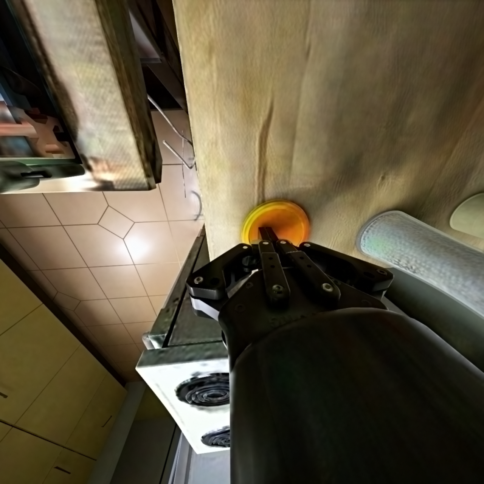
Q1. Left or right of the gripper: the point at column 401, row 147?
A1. Right.

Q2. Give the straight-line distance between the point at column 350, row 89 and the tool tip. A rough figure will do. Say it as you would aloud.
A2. Fourteen centimetres.

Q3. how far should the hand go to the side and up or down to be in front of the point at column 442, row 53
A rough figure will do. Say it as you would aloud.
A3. Right: thirteen centimetres and up: fifteen centimetres.

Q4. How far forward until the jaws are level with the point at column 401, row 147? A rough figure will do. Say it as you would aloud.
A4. One centimetre.

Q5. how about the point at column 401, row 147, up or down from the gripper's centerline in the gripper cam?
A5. Up.

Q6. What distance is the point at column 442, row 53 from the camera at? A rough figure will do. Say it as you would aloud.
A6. Twelve centimetres.

